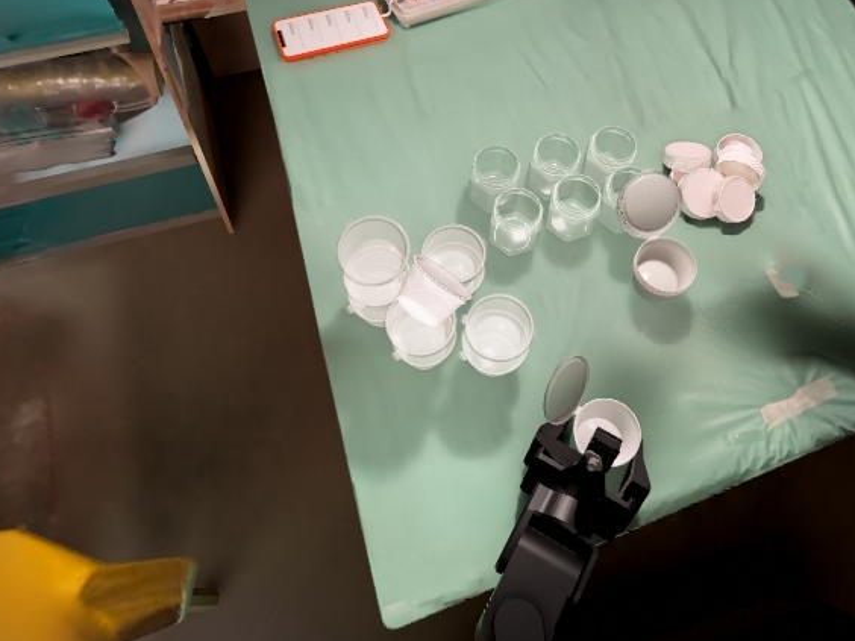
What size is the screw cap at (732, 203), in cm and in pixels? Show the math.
Physical size ≈ 5.6 cm
Opposite edges: (732, 176), (732, 222)
Size in pixels = 222 - 176 = 46 px
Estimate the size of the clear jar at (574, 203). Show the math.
Physical size ≈ 8.0 cm
Opposite edges: (568, 240), (579, 174)
Size in pixels = sqrt((579 - 568)^2 + (240 - 174)^2) = 67 px
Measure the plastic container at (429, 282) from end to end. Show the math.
Physical size ≈ 5.7 cm
Opposite edges: (407, 275), (453, 312)
Size in pixels = sqrt((453 - 407)^2 + (312 - 275)^2) = 59 px
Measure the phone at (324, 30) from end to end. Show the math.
Physical size ≈ 15.1 cm
Opposite edges: (277, 42), (383, 17)
Size in pixels = sqrt((383 - 277)^2 + (42 - 17)^2) = 109 px
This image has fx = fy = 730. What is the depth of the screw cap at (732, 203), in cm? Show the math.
Distance = focal length * physical size / size in pixels = 730 * 5.6 / 46 = 88.9 cm
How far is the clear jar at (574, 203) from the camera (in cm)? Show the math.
Distance = focal length * physical size / size in pixels = 730 * 8.0 / 67 = 87.2 cm
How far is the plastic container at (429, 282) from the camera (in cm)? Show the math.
Distance = focal length * physical size / size in pixels = 730 * 5.7 / 59 = 70.5 cm
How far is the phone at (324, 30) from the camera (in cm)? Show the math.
Distance = focal length * physical size / size in pixels = 730 * 15.1 / 109 = 101.1 cm
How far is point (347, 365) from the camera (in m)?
0.803
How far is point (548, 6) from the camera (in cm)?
105.4
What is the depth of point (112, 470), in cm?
127.8
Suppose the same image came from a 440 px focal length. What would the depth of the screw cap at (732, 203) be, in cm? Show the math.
Distance = focal length * physical size / size in pixels = 440 * 5.6 / 46 = 53.6 cm
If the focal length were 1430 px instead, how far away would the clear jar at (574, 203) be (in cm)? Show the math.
Distance = focal length * physical size / size in pixels = 1430 * 8.0 / 67 = 170.7 cm
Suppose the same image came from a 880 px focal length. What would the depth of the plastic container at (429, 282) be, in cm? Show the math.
Distance = focal length * physical size / size in pixels = 880 * 5.7 / 59 = 85.0 cm
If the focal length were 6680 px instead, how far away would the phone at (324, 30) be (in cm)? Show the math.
Distance = focal length * physical size / size in pixels = 6680 * 15.1 / 109 = 925.4 cm
